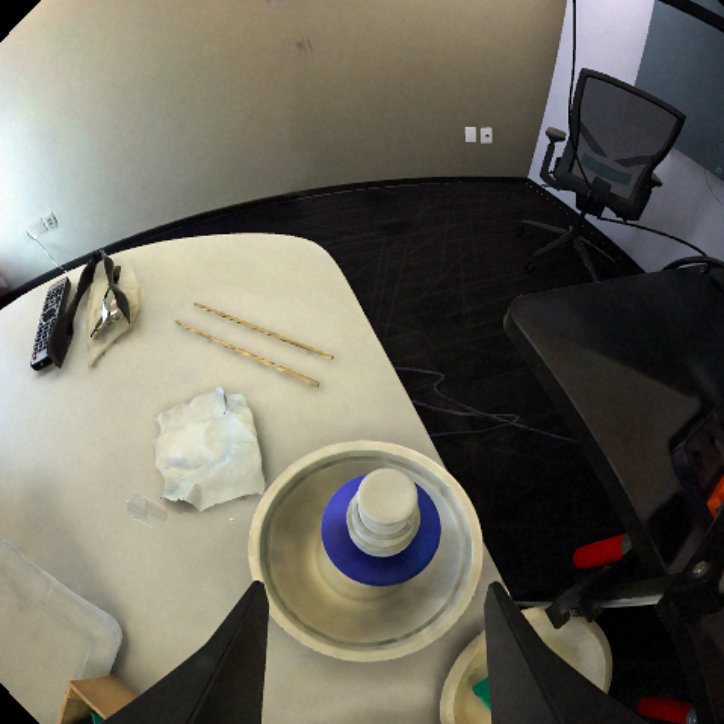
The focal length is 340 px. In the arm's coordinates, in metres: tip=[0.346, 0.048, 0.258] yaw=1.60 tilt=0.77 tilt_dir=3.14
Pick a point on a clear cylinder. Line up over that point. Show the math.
Clear cylinder: pixel (156, 514)
Spot straight below the gripper: (370, 589)
Offset right in the image ≈ -0.184 m
Offset up in the image ≈ 0.038 m
Image right, in the arm's axes = (cos(yaw), sin(yaw)) = (cos(1.60), sin(1.60)) = (-0.029, 1.000)
Image up, in the arm's axes = (-sin(yaw), cos(yaw)) = (-1.000, -0.029)
Move = offset right * image right + offset up * image up = -0.184 * (-0.029, 1.000) + 0.038 * (-1.000, -0.029) = (-0.033, -0.185) m
Target = tip + move = (0.346, 0.048) + (-0.033, -0.185) = (0.313, -0.137) m
Length of the move = sqrt((-0.033)^2 + (-0.185)^2) = 0.188 m
Lined up to begin with (within 0.02 m)? 0.188 >= 0.02, so no
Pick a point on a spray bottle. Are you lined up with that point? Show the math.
Spray bottle: pixel (383, 526)
Spot straight below the gripper: (370, 589)
Offset right in the image ≈ 0.002 m
Offset up in the image ≈ 0.022 m
Image right, in the arm's axes = (cos(yaw), sin(yaw)) = (cos(1.60), sin(1.60)) = (-0.029, 1.000)
Image up, in the arm's axes = (-sin(yaw), cos(yaw)) = (-1.000, -0.029)
Move = offset right * image right + offset up * image up = 0.002 * (-0.029, 1.000) + 0.022 * (-1.000, -0.029) = (-0.022, 0.001) m
Target = tip + move = (0.346, 0.048) + (-0.022, 0.001) = (0.324, 0.049) m
Length of the move = sqrt((-0.022)^2 + 0.001^2) = 0.022 m
Lined up (within 0.02 m)? 0.022 >= 0.02, so no
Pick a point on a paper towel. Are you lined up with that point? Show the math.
Paper towel: pixel (210, 436)
Spot straight below the gripper: (370, 589)
Offset right in the image ≈ -0.153 m
Offset up in the image ≈ 0.126 m
Image right, in the arm's axes = (cos(yaw), sin(yaw)) = (cos(1.60), sin(1.60)) = (-0.029, 1.000)
Image up, in the arm's axes = (-sin(yaw), cos(yaw)) = (-1.000, -0.029)
Move = offset right * image right + offset up * image up = -0.153 * (-0.029, 1.000) + 0.126 * (-1.000, -0.029) = (-0.122, -0.157) m
Target = tip + move = (0.346, 0.048) + (-0.122, -0.157) = (0.224, -0.109) m
Length of the move = sqrt((-0.122)^2 + (-0.157)^2) = 0.199 m
Lined up (within 0.02 m)? 0.199 >= 0.02, so no
